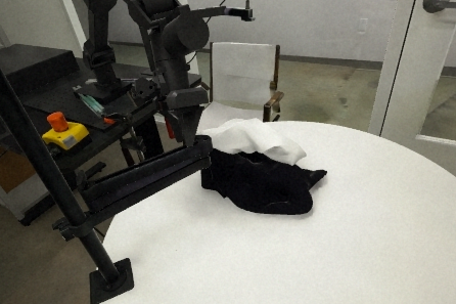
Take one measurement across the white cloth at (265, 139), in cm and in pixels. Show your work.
Actual span ≈ 27.8 cm
Opposite edges: (206, 129), (300, 146)
Span in pixels = sqrt((300 - 206)^2 + (146 - 129)^2) = 96 px
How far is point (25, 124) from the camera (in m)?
0.371
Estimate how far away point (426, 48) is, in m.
1.271
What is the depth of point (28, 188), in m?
1.824
